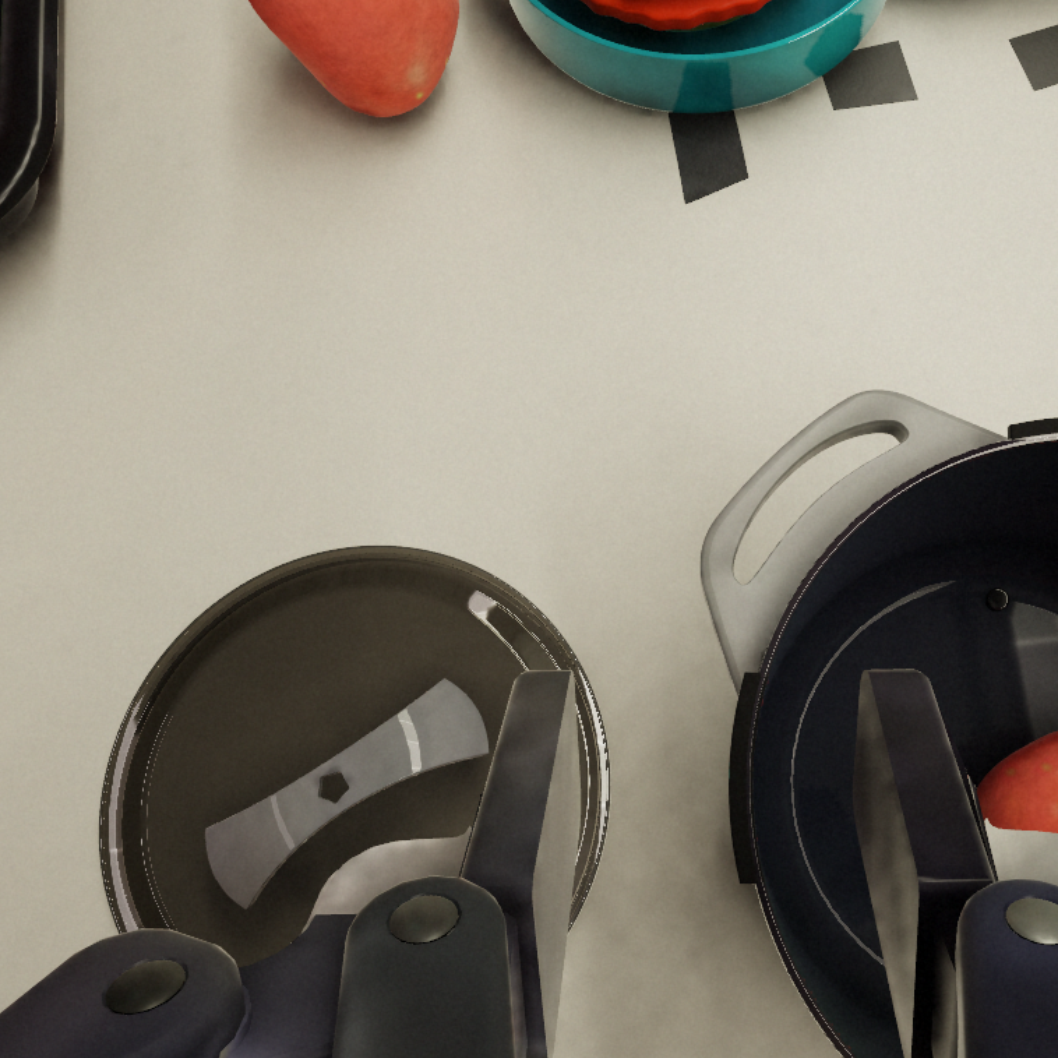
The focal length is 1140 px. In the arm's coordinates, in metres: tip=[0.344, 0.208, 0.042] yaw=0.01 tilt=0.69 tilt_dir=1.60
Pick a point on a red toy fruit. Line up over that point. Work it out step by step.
Red toy fruit: pixel (363, 14)
Where the gripper would land: (715, 801)
Gap right in the picture ≈ -0.082 m
Gap up in the picture ≈ 0.181 m
Picture right, in the arm's axes = (cos(yaw), sin(yaw)) = (cos(0.01), sin(0.01)) = (1.000, 0.010)
Picture up, in the arm's axes = (-sin(yaw), cos(yaw)) = (-0.010, 1.000)
Move = gap right × picture right + gap up × picture up = -0.082 × (1.000, 0.010) + 0.181 × (-0.010, 1.000) = (-0.084, 0.180) m
New position = tip + move = (0.344, 0.208) + (-0.084, 0.180) = (0.260, 0.388) m
Distance to move = √((-0.084)² + 0.180²) = 0.199 m
Already lined up (within 0.02 m)? 0.199 ≥ 0.02, so no
